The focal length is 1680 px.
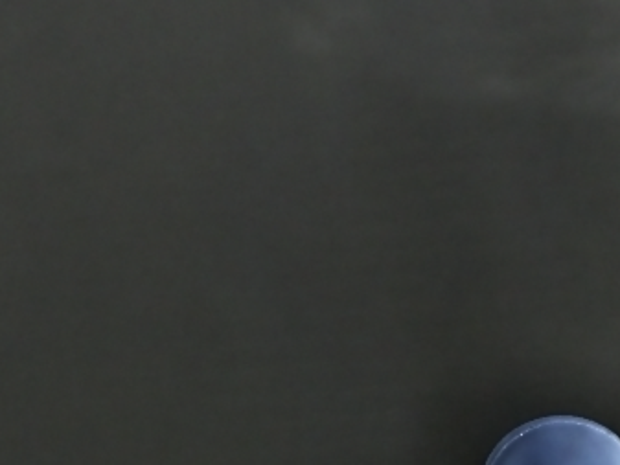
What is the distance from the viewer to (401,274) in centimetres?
16.9

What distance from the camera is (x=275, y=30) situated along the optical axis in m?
0.164

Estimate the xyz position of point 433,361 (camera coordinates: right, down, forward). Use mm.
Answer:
(13, 13, 171)

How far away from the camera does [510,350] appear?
17.1cm

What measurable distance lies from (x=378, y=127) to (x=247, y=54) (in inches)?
0.58

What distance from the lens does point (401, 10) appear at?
164 millimetres

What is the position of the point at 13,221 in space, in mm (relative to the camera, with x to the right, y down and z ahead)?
(-30, -1, 168)

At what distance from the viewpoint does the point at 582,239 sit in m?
0.168

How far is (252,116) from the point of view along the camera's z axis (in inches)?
6.53

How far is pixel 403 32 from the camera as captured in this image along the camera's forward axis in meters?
0.164

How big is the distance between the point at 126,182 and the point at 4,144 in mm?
12

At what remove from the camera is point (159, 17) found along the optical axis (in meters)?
0.164

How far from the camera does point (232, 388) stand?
17.2 cm

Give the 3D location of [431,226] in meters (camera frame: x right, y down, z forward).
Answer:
(0.012, -0.001, 0.168)
